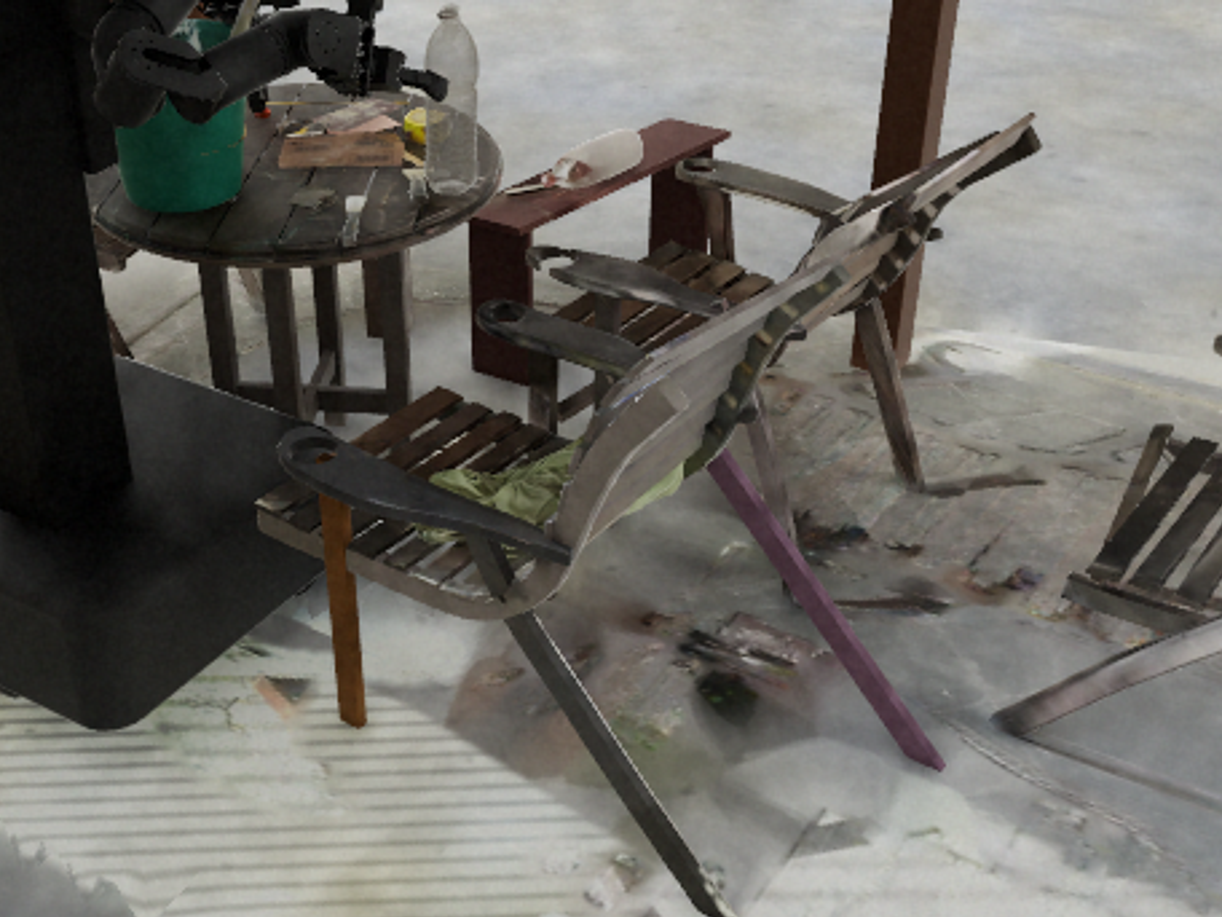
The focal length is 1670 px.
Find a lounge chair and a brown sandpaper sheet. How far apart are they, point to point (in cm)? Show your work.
Lounge chair: at (695, 371), depth ≈ 225.6 cm
Brown sandpaper sheet: at (363, 146), depth ≈ 299.1 cm
Offset in the image plane ≈ 69.5 cm
Depth offset = 299.1 − 225.6 = 73.5 cm
Distance = √(offset in the image plane² + depth offset²) = √(69.5² + 73.5²) = 101.2 cm
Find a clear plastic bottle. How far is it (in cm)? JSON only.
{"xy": [454, 119], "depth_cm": 275.1}
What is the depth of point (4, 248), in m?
2.338
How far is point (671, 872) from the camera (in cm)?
237.8
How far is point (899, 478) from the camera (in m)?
3.251
